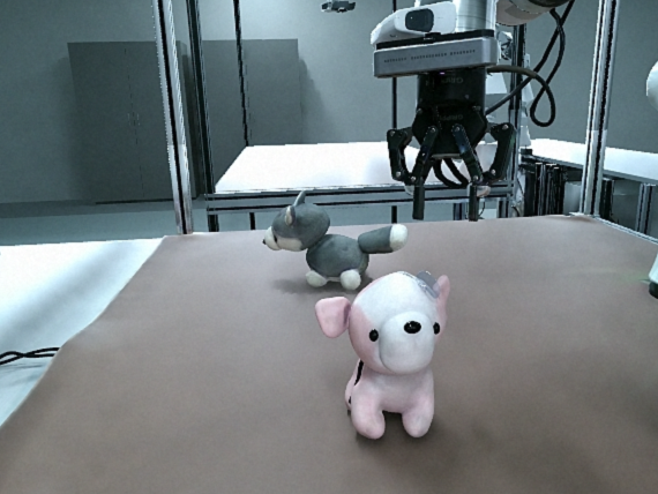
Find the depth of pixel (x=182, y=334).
Approximately 85.2 cm.
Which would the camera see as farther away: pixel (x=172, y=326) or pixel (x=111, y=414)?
Pixel (x=172, y=326).
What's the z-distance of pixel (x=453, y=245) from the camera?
Approximately 131.2 cm.
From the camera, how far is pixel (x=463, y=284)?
Approximately 103.1 cm.
